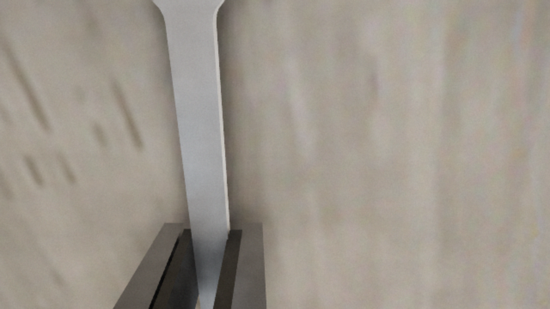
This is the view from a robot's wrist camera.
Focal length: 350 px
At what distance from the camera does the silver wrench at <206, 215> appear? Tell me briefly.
The depth of the silver wrench at <206, 215> is 6.7 cm.

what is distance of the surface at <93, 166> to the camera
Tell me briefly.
The surface at <93, 166> sits 7.9 cm from the camera.

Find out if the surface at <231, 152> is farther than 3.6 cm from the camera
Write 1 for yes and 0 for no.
1

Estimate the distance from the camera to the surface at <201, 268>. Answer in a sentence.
Relative to the camera, the surface at <201, 268> sits at a depth of 7.3 cm.

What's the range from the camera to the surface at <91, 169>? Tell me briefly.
The scene depth at the surface at <91, 169> is 7.9 cm.

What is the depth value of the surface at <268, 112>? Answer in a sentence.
The camera sees the surface at <268, 112> at a depth of 7.4 cm.

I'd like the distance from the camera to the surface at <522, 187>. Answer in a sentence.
The picture puts the surface at <522, 187> at a depth of 8.3 cm.

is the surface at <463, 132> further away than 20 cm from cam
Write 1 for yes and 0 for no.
0

